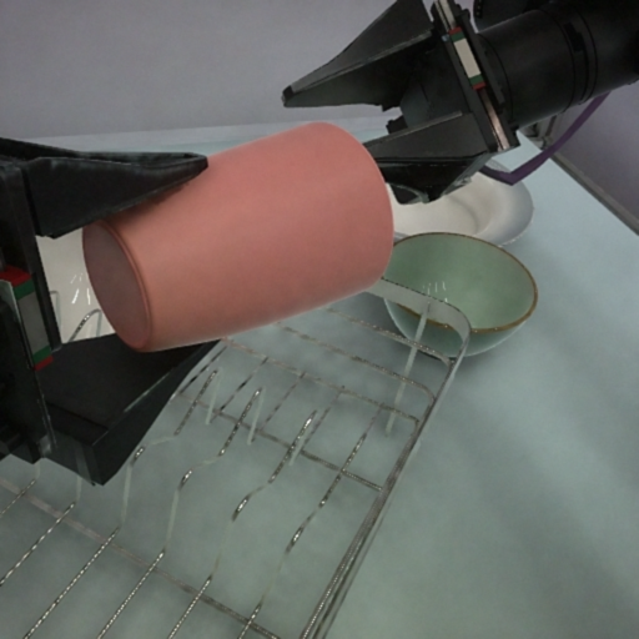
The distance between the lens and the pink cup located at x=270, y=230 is 0.243 m.
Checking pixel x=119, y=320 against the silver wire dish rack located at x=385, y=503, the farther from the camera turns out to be the silver wire dish rack located at x=385, y=503.
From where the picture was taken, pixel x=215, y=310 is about 0.241 m away.
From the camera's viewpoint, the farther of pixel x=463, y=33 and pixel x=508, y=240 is pixel x=508, y=240.
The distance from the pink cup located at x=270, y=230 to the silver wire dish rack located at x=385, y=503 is 0.135 m.
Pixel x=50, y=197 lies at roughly 0.190 m from the camera.
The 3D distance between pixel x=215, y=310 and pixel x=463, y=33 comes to 0.192 m.
